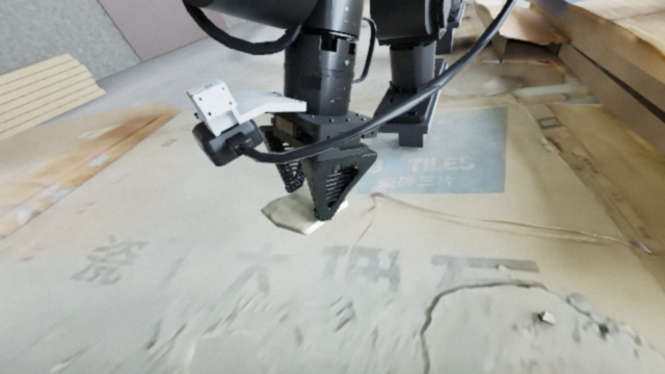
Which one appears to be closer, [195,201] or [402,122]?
[402,122]

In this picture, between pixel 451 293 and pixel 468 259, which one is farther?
pixel 468 259

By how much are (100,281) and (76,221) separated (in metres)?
0.161

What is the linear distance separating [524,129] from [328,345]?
453 mm

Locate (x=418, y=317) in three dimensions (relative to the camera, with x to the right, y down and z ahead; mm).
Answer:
(87, 132, 245)

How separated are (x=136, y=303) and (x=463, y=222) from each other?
0.455 meters

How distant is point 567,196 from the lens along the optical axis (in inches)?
11.80

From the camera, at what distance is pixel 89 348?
303mm

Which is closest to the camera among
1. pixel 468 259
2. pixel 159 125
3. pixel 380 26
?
pixel 468 259

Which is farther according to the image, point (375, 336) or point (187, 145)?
point (187, 145)

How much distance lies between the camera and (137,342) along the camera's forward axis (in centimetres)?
29.2

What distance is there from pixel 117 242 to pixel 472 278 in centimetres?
55.9

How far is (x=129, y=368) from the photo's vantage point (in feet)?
0.893

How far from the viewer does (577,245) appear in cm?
25.9

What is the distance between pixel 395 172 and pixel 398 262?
16.5 centimetres

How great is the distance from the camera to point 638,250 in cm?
24.3

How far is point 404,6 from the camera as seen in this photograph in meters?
0.275

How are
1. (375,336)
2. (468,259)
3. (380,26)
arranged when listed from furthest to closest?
(380,26) → (468,259) → (375,336)

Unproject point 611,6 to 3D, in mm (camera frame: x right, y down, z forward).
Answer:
(509, -329, 442)

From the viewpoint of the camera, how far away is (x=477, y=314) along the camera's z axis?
23.2cm

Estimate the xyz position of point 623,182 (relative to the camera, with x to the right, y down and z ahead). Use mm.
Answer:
(360, -6, 300)

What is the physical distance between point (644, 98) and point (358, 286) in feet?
1.622

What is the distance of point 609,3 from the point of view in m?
0.454
